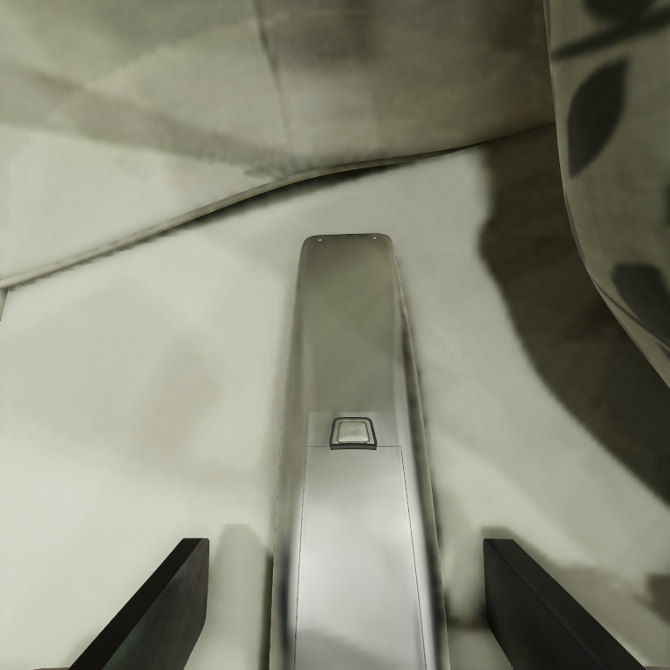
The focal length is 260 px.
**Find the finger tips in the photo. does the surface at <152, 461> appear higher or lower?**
higher

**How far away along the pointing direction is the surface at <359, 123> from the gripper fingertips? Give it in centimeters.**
5.8 centimeters

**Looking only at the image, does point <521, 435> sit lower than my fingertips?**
nope

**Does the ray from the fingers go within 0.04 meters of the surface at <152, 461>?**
nope

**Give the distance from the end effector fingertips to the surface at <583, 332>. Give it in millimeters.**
124 millimeters

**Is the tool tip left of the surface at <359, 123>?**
yep

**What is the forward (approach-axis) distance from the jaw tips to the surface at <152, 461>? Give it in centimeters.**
1.1 centimeters

